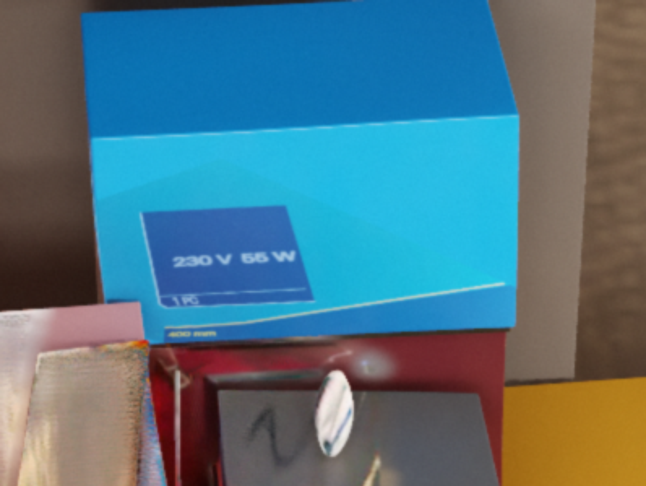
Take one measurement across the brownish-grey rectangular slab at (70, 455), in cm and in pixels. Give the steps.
Actual size: about 11.1 cm
Edge pixels: (22, 449), (137, 464)
Size in pixels = sqrt((137 - 22)^2 + (464 - 449)^2) = 116 px
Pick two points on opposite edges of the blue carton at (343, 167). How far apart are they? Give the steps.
Actual size: about 41.5 cm
Edge pixels: (91, 179), (517, 159)
Size in pixels = sqrt((517 - 91)^2 + (179 - 159)^2) = 426 px
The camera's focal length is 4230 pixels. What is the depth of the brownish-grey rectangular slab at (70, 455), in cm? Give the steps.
Distance = focal length * actual size / size in pixels = 4230 * 11.1 / 116 = 404.8 cm
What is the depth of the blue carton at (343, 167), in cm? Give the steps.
Distance = focal length * actual size / size in pixels = 4230 * 41.5 / 426 = 412.1 cm
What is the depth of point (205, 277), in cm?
420.6
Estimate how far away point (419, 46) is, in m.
4.176
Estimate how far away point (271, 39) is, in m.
4.179
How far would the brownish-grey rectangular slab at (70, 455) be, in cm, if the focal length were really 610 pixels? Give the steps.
Distance = focal length * actual size / size in pixels = 610 * 11.1 / 116 = 58.4 cm
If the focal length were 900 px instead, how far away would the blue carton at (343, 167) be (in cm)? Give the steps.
Distance = focal length * actual size / size in pixels = 900 * 41.5 / 426 = 87.7 cm
